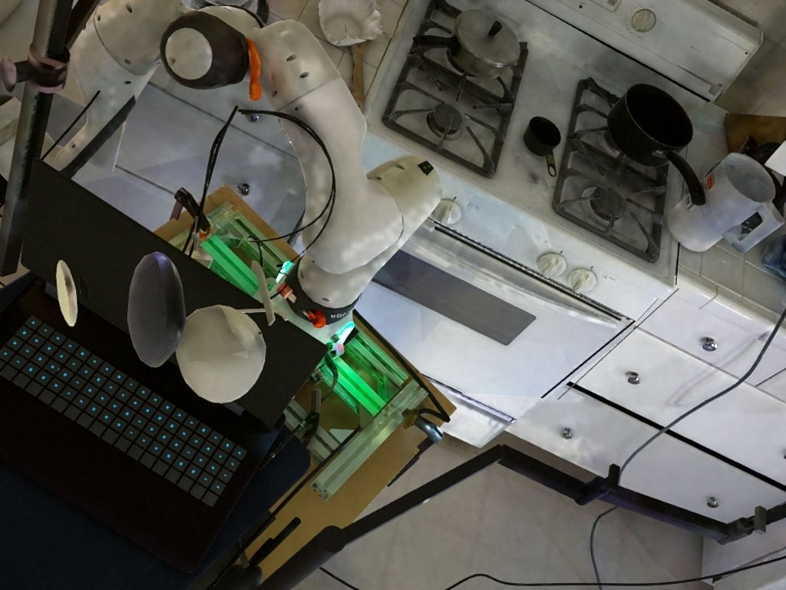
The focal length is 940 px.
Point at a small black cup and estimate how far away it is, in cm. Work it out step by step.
Pixel: (539, 140)
Edge pixels: (535, 154), (560, 133)
Span in the image = √((560 − 535)² + (154 − 133)²) = 33 px
Actual span ≈ 7.5 cm
Distance from the camera = focal length × actual span / span in the image = 940 × 7.5 / 33 = 213.6 cm
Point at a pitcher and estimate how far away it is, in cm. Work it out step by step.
Pixel: (724, 198)
Edge pixels: (693, 250), (769, 175)
Span in the image = √((769 − 693)² + (250 − 175)²) = 107 px
Actual span ≈ 22.2 cm
Distance from the camera = focal length × actual span / span in the image = 940 × 22.2 / 107 = 195.0 cm
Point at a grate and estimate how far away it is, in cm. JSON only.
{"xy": [587, 85], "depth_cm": 224.5}
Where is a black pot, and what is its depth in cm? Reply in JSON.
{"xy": [639, 121], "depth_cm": 221.3}
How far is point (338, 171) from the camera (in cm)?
130.6
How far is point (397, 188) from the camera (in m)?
1.355
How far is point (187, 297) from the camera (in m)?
1.140
